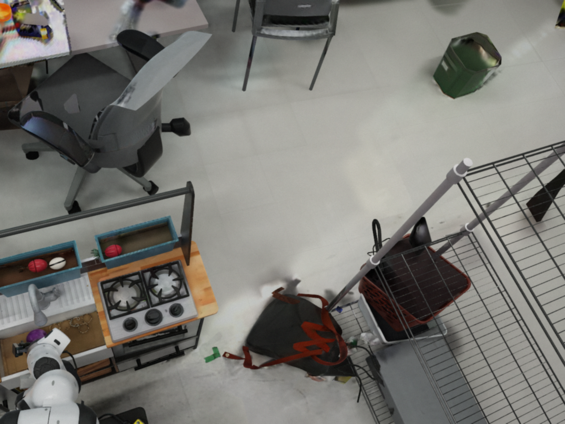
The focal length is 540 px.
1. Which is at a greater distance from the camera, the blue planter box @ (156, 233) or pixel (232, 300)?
pixel (232, 300)
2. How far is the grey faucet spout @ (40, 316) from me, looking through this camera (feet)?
5.4
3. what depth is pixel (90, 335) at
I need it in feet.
6.2
